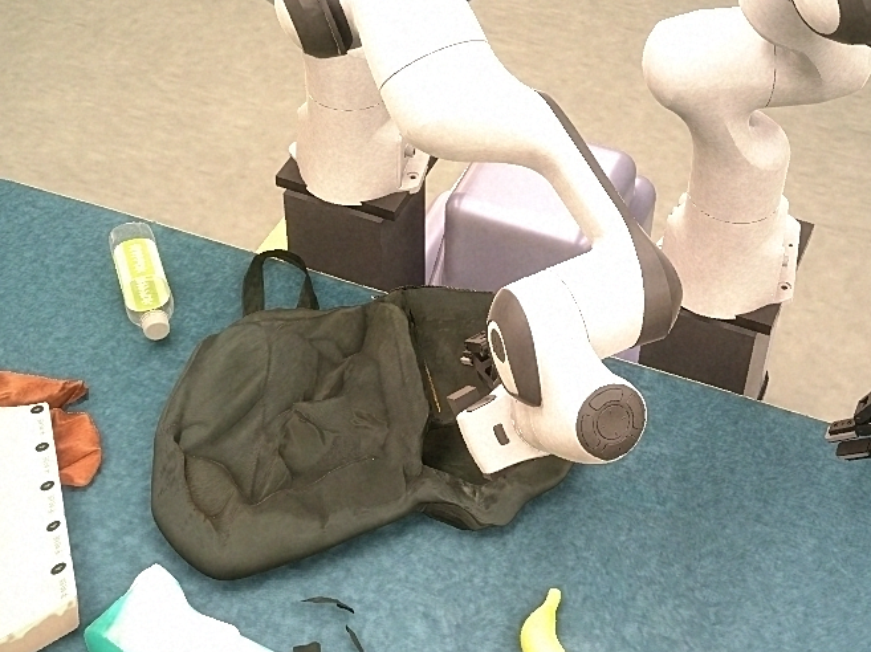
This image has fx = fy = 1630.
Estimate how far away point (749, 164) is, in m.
1.817
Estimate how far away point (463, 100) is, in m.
1.450
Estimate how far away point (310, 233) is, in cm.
214.9
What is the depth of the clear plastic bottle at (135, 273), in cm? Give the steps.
Physical span: about 5.3 cm
Edge pixels: (119, 279), (162, 266)
Span in the image = sqrt((162 - 119)^2 + (279 - 266)^2) = 45 px
Depth = focal length * physical span / span in the image = 1630 * 5.3 / 45 = 192.0 cm
